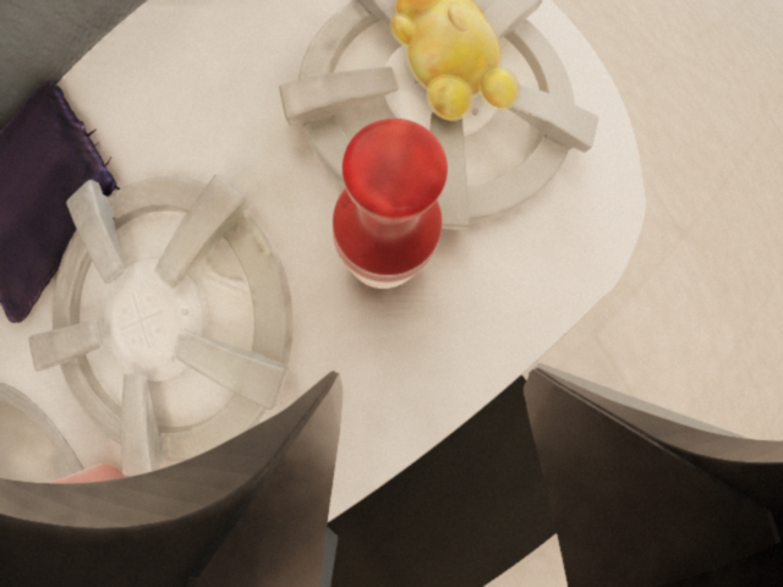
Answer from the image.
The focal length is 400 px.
Quick one: is point <252, 116> leftward of the tool tip? Write 1 for yes and 0 for no. 1
Tell the distance of the fingers tips to the yellow toy at pixel <465, 66>. A rough figure will do. roughly 4 inches
Work out how far the gripper fingertips are from the red bottle at pixel <399, 236>. A rough figure will do. roughly 2 inches
I'm aiming for point <635, 202>: left or right from here? right
